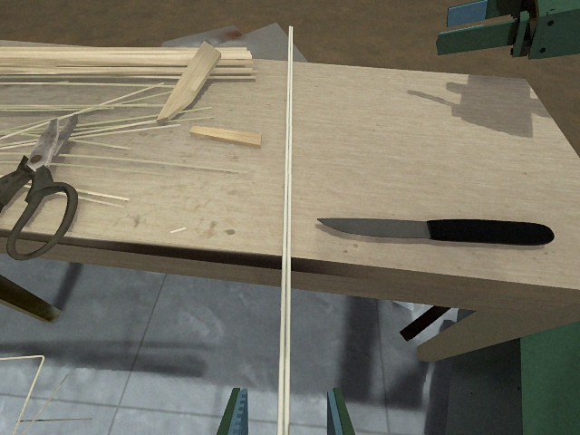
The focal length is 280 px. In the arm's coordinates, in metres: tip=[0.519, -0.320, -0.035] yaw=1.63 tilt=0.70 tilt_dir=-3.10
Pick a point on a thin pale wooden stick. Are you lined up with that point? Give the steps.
Thin pale wooden stick: pixel (281, 348)
Where the gripper would land, going straight down: (286, 412)
Offset right in the picture ≈ -0.004 m
Offset up in the picture ≈ 0.038 m
Picture right, in the arm's axes = (cos(yaw), sin(yaw)) = (cos(1.63), sin(1.63)) = (-0.059, 0.998)
Picture up, in the arm's axes = (-sin(yaw), cos(yaw)) = (-0.998, -0.059)
Move = offset right × picture right + offset up × picture up = -0.004 × (-0.059, 0.998) + 0.038 × (-0.998, -0.059) = (-0.038, -0.006) m
Goal = tip + move = (0.519, -0.320) + (-0.038, -0.006) = (0.481, -0.326) m
Distance to move = √((-0.038)² + (-0.006)²) = 0.038 m
Lined up (within 0.02 m)? 0.038 ≥ 0.02, so no
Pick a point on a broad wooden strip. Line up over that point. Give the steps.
Broad wooden strip: pixel (197, 69)
Where the gripper would land, going straight down: (286, 412)
Offset right in the picture ≈ -0.126 m
Offset up in the picture ≈ 0.390 m
Picture right, in the arm's axes = (cos(yaw), sin(yaw)) = (cos(1.63), sin(1.63)) = (-0.059, 0.998)
Picture up, in the arm's axes = (-sin(yaw), cos(yaw)) = (-0.998, -0.059)
Move = offset right × picture right + offset up × picture up = -0.126 × (-0.059, 0.998) + 0.390 × (-0.998, -0.059) = (-0.382, -0.149) m
Goal = tip + move = (0.519, -0.320) + (-0.382, -0.149) = (0.137, -0.469) m
Distance to move = √((-0.382)² + (-0.149)²) = 0.410 m
Lined up before moving (within 0.02 m)? 0.410 ≥ 0.02, so no
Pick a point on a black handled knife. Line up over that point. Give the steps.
Black handled knife: pixel (493, 228)
Where the gripper would land, going straight down: (286, 412)
Offset right in the picture ≈ 0.186 m
Offset up in the picture ≈ 0.135 m
Picture right, in the arm's axes = (cos(yaw), sin(yaw)) = (cos(1.63), sin(1.63)) = (-0.059, 0.998)
Picture up, in the arm's axes = (-sin(yaw), cos(yaw)) = (-0.998, -0.059)
Move = offset right × picture right + offset up × picture up = 0.186 × (-0.059, 0.998) + 0.135 × (-0.998, -0.059) = (-0.146, 0.178) m
Goal = tip + move = (0.519, -0.320) + (-0.146, 0.178) = (0.373, -0.142) m
Distance to move = √((-0.146)² + 0.178²) = 0.230 m
Lined up before moving (within 0.02 m)? 0.230 ≥ 0.02, so no
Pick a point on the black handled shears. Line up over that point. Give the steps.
Black handled shears: pixel (41, 186)
Where the gripper would land, going straight down: (286, 412)
Offset right in the picture ≈ -0.240 m
Offset up in the picture ≈ 0.181 m
Picture right, in the arm's axes = (cos(yaw), sin(yaw)) = (cos(1.63), sin(1.63)) = (-0.059, 0.998)
Picture up, in the arm's axes = (-sin(yaw), cos(yaw)) = (-0.998, -0.059)
Move = offset right × picture right + offset up × picture up = -0.240 × (-0.059, 0.998) + 0.181 × (-0.998, -0.059) = (-0.166, -0.250) m
Goal = tip + move = (0.519, -0.320) + (-0.166, -0.250) = (0.353, -0.570) m
Distance to move = √((-0.166)² + (-0.250)²) = 0.300 m
Lined up before moving (within 0.02 m)? 0.300 ≥ 0.02, so no
